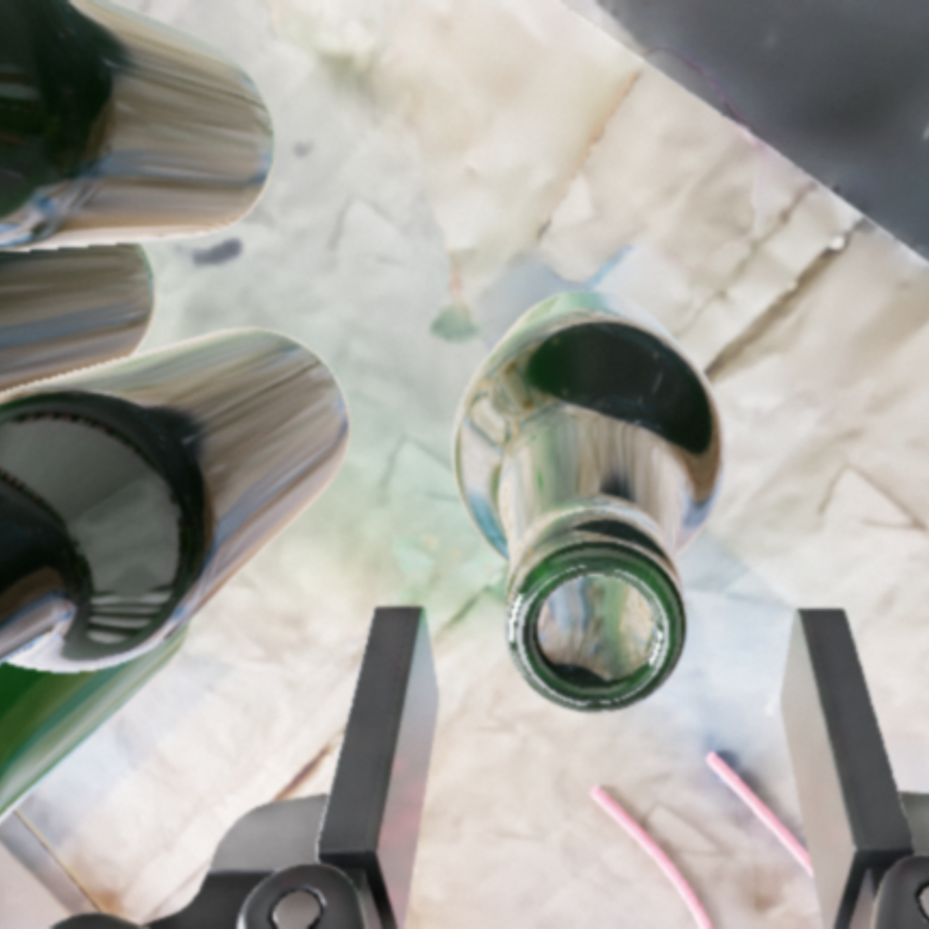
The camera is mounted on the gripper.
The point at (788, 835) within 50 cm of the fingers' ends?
Yes
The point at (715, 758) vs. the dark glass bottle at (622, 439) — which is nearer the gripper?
dark glass bottle at (622, 439)
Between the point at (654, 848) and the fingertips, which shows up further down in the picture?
The point at (654, 848)
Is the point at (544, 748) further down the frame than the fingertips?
Yes
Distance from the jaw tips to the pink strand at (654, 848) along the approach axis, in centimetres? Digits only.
13.7
